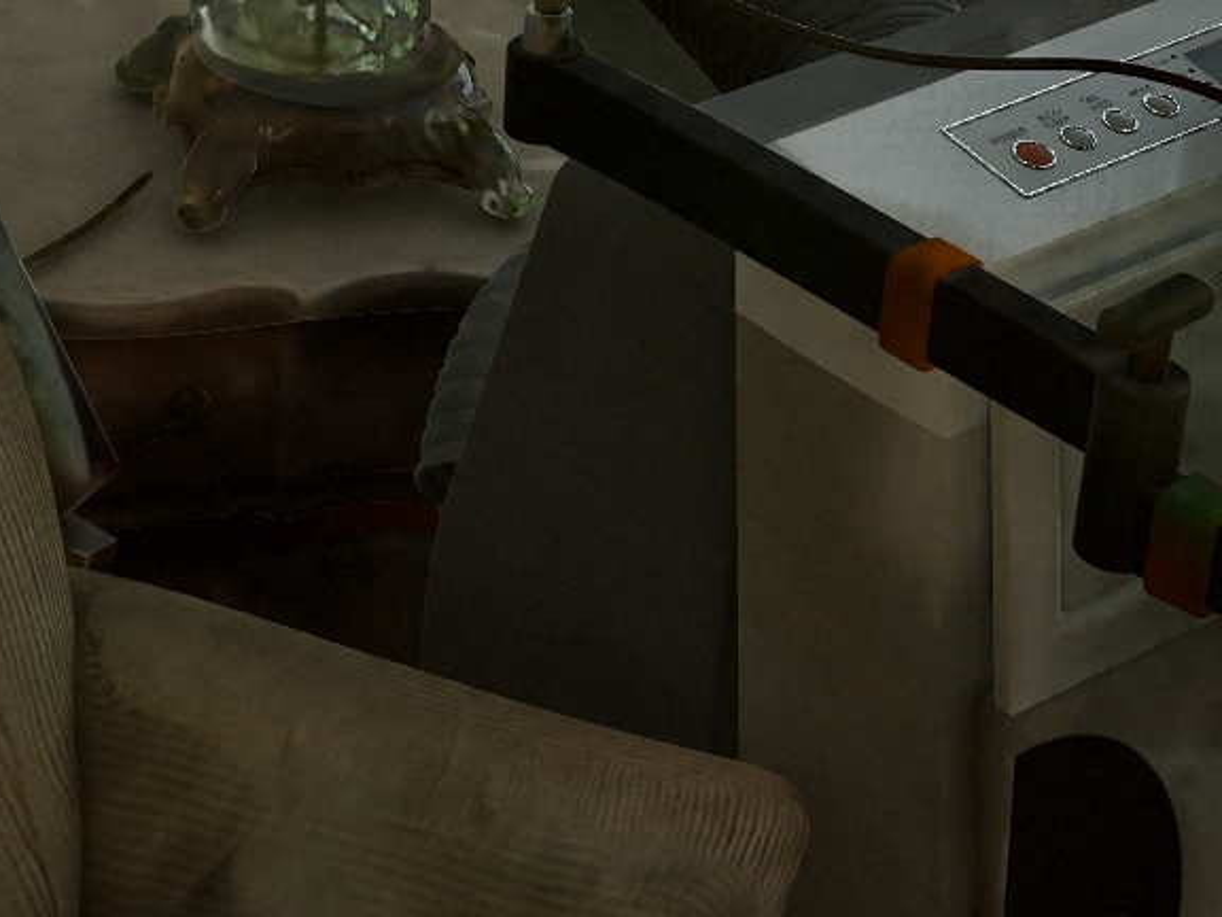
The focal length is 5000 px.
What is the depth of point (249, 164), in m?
2.392
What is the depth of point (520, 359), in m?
2.092
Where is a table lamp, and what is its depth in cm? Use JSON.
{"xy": [346, 73], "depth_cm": 241.3}
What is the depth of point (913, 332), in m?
1.358
